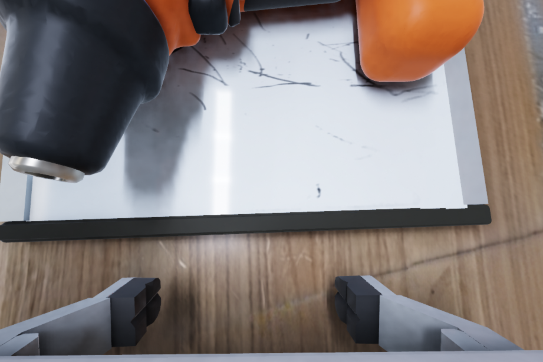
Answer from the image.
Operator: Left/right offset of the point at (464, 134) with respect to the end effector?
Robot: Something like 5.1 inches right.
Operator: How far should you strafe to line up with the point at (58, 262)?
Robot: From here, 4.6 inches left.
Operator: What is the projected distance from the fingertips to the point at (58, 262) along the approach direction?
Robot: Roughly 1.1 inches ahead of the tips.
